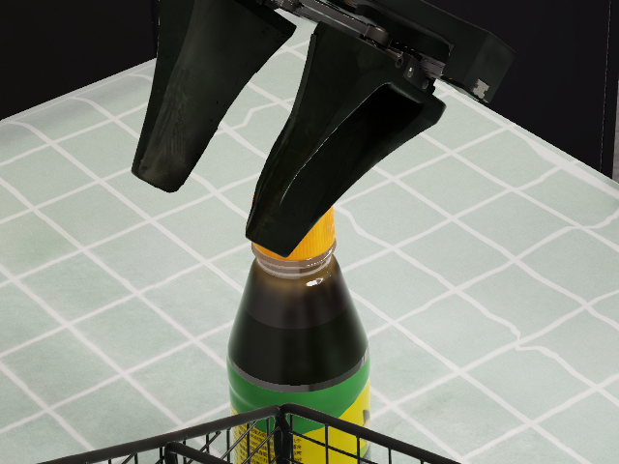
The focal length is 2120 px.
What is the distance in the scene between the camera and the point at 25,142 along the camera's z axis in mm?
1120

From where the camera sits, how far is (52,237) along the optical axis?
1.05 meters

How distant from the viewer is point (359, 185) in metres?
1.08

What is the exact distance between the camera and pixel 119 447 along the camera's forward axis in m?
0.65

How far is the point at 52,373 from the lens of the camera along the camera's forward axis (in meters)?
0.96

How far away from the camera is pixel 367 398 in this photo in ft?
2.73

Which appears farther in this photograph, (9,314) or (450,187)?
(450,187)

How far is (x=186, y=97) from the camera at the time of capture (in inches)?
28.04

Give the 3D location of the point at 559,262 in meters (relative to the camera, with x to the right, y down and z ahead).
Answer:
(0.120, 0.015, 1.017)

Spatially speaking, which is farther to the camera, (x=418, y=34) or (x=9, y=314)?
(x=9, y=314)

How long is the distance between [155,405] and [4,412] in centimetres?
6.6

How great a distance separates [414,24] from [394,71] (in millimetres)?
16

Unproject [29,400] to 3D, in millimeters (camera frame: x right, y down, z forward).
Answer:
(-124, 75, 941)

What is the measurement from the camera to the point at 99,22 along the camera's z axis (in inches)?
60.77

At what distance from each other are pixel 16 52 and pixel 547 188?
2.319ft

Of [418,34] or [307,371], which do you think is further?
[307,371]

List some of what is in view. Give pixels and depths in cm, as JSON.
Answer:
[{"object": "black wire rack", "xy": [282, 452], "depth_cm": 75.4}]

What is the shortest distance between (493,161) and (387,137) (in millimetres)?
408
